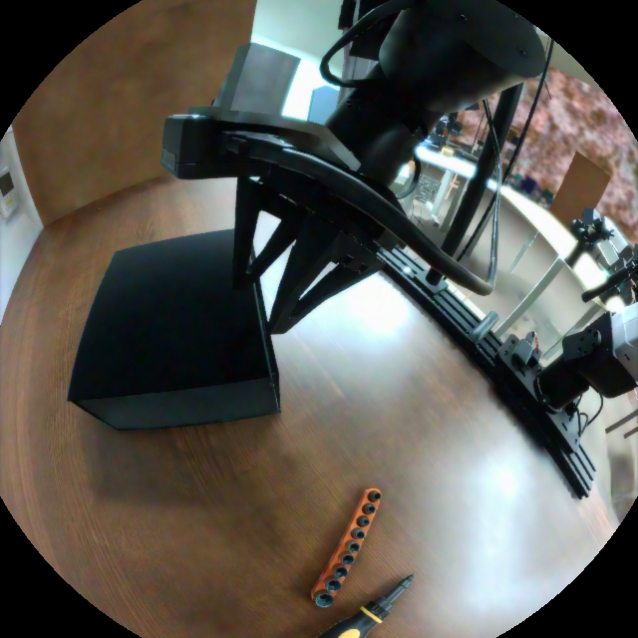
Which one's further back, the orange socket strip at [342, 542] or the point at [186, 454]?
the point at [186, 454]

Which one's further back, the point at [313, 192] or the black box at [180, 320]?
the black box at [180, 320]

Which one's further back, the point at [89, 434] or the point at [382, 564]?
the point at [89, 434]

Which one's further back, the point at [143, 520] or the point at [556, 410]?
the point at [556, 410]

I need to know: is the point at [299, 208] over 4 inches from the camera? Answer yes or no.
yes

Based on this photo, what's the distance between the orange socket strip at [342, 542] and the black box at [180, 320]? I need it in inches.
around 9.2 inches

